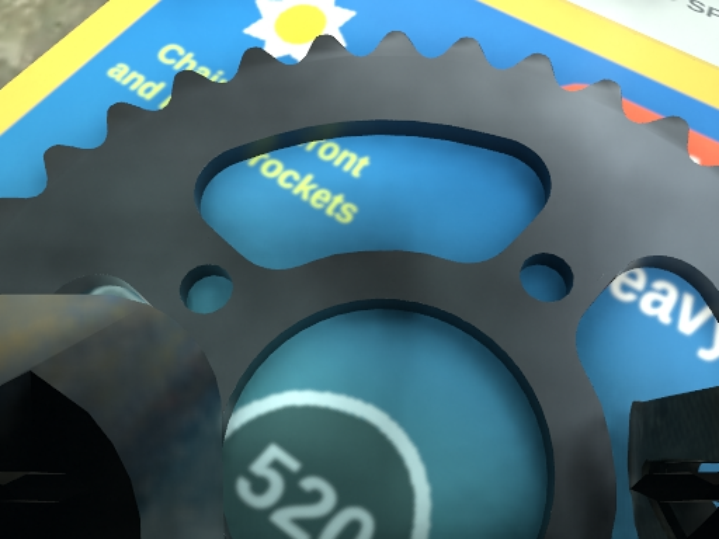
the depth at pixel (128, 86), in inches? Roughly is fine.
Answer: I'd say 6 in.
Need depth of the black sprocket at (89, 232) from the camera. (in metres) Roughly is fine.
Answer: About 0.14 m.
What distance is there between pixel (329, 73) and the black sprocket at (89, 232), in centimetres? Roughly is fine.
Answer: Straight line: 6 cm.
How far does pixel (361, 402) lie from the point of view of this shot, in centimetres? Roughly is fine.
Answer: Maybe 13 cm.
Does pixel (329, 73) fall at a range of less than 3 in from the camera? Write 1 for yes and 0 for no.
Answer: 0
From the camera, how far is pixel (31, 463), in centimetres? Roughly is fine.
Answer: It's roughly 2 cm from the lens.
